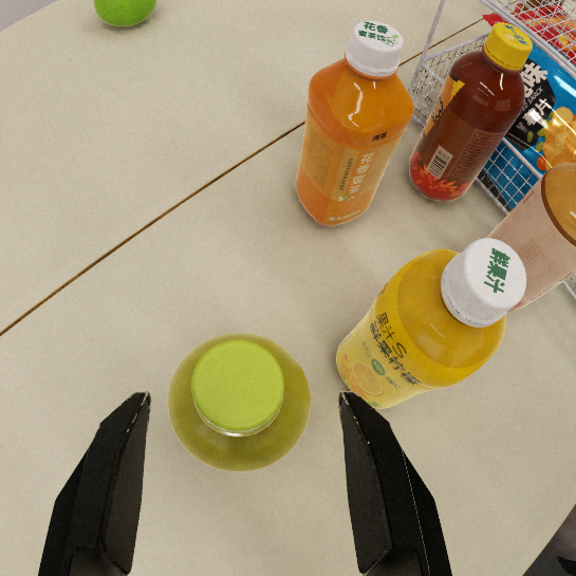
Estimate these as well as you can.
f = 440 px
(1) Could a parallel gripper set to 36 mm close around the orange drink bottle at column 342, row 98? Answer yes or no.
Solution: No
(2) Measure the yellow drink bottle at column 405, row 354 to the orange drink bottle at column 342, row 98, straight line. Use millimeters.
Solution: 141
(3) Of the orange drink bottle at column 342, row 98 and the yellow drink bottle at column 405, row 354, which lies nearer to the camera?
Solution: yellow drink bottle
